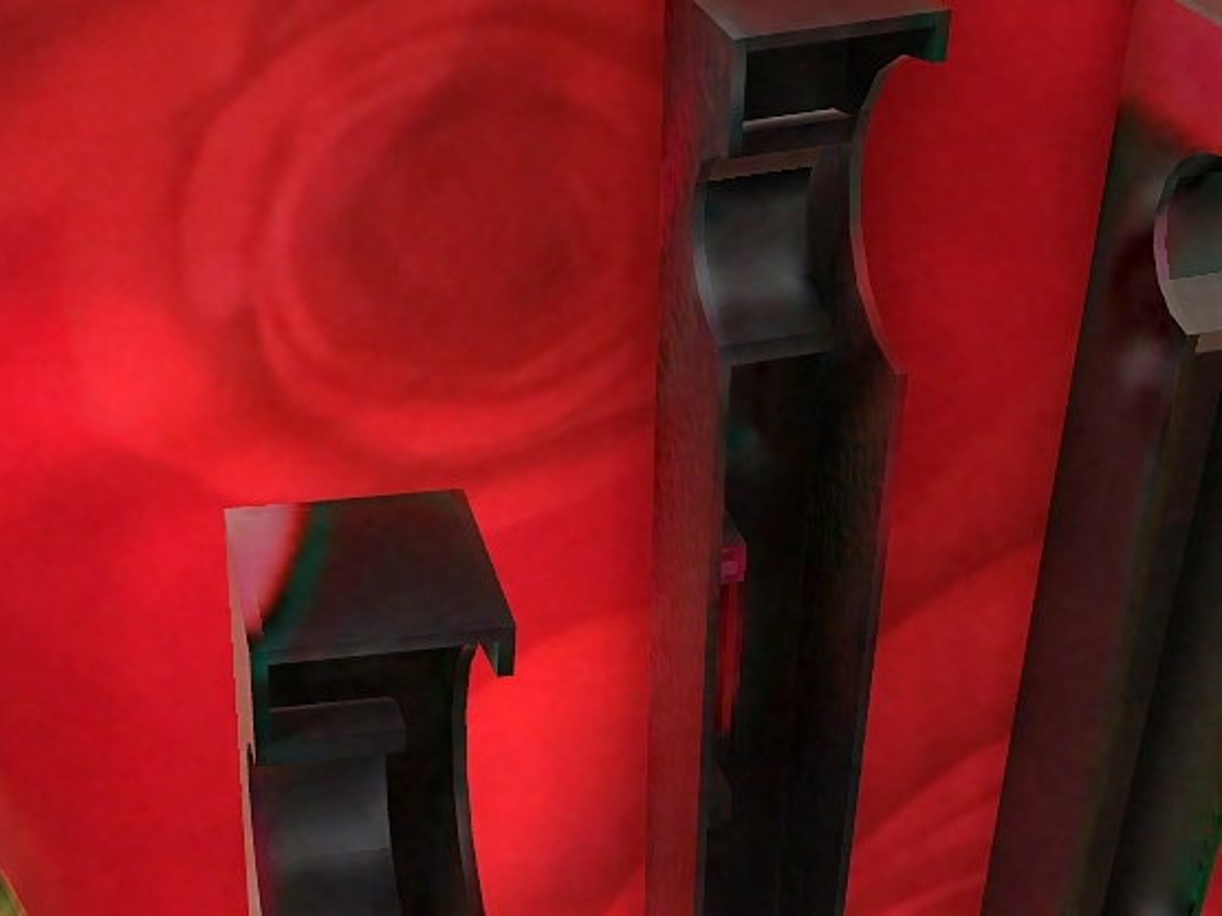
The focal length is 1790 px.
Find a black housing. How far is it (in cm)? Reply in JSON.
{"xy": [313, 738], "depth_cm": 16.2}
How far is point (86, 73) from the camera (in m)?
0.201
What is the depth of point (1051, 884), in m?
0.282
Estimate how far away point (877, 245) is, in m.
0.231
